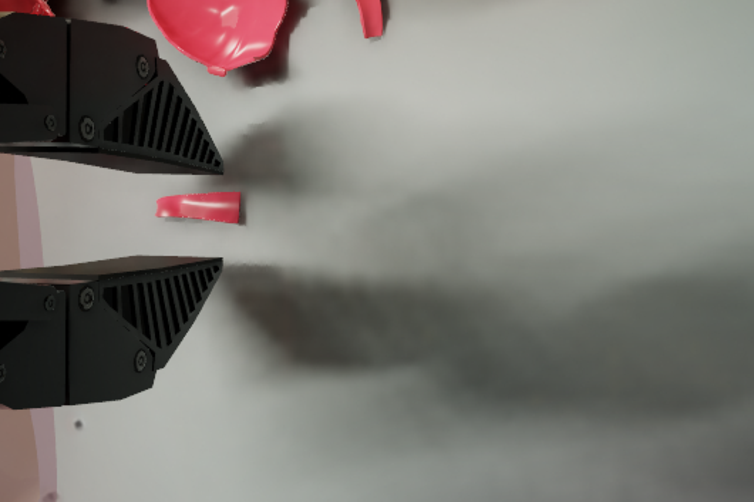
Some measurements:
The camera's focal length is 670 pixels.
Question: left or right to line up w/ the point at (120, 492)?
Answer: left

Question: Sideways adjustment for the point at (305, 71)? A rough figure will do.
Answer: right 0.03 m

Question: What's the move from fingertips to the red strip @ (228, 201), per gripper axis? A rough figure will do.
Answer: right 0.01 m; up 0.00 m; forward 0.02 m

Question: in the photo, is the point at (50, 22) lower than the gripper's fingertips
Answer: no

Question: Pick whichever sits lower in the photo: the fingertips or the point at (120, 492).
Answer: the point at (120, 492)

